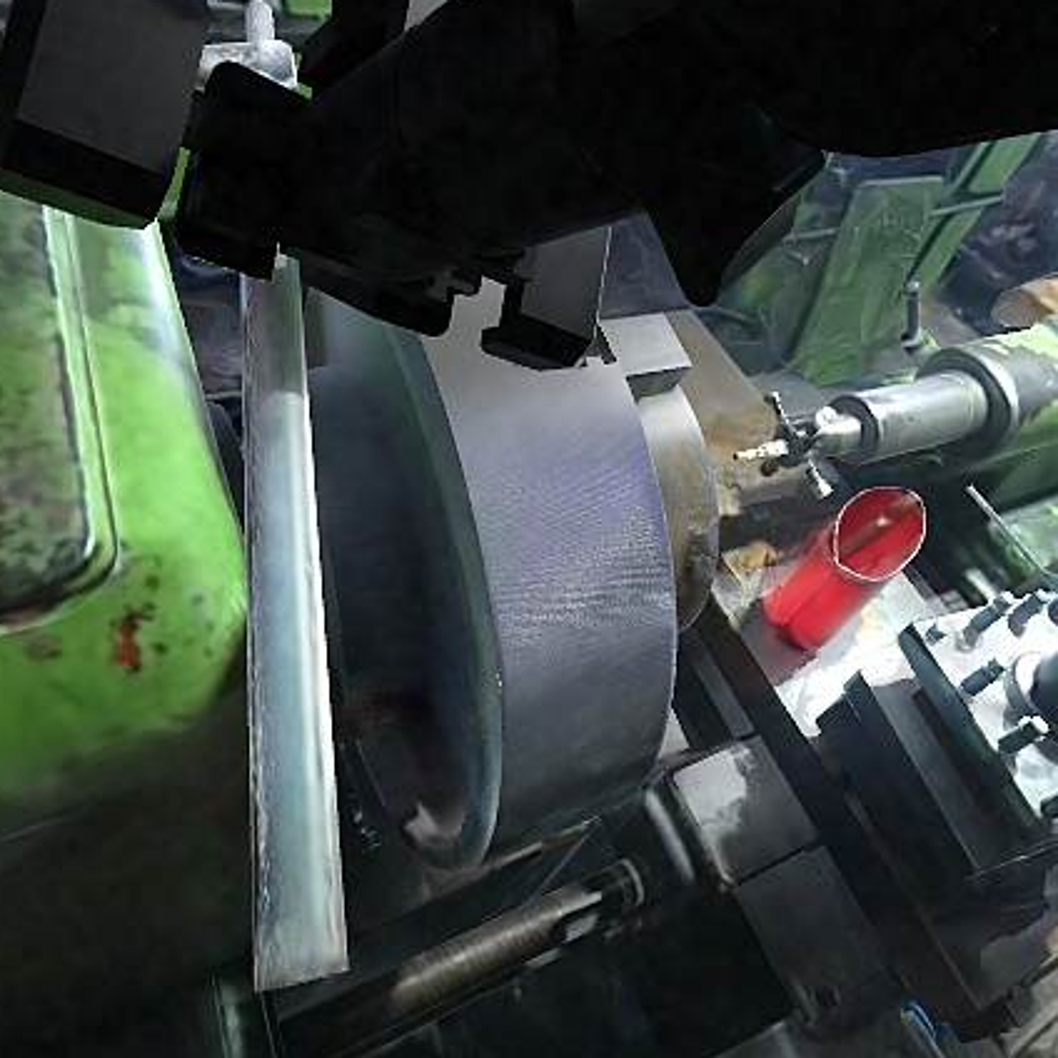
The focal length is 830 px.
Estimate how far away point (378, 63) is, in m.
0.189
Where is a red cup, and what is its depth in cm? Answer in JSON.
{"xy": [882, 542], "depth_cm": 71.8}
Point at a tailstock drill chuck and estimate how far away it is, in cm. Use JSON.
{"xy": [849, 432], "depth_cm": 70.0}
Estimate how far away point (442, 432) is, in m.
0.360
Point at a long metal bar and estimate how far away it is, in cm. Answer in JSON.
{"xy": [283, 767], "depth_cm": 20.2}
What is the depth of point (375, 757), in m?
0.602
